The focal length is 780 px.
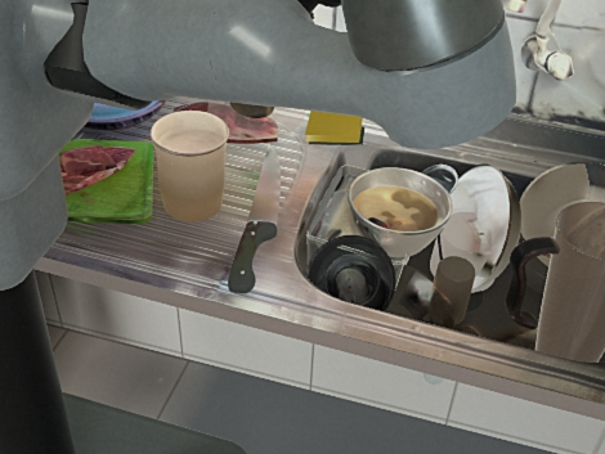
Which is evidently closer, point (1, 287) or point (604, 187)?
point (1, 287)

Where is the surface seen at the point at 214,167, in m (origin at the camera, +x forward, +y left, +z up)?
(1.115, 0.126, 0.085)

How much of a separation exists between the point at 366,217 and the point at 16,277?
533mm

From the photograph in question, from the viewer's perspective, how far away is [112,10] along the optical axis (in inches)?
24.37

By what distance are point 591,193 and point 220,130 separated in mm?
617

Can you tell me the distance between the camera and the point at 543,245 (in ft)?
3.398

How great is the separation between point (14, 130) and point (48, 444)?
2.025 feet

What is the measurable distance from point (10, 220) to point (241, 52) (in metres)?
0.408

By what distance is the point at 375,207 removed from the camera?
47.99 inches

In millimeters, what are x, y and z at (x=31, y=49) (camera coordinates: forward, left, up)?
(677, 233, 153)

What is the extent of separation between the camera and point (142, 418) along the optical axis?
1.633m

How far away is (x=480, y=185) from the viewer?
50.61 inches

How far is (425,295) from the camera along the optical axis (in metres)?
1.225

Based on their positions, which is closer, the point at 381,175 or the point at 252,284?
the point at 252,284

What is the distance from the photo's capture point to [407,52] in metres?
0.428

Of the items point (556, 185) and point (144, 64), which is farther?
point (556, 185)

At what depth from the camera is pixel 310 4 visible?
871 millimetres
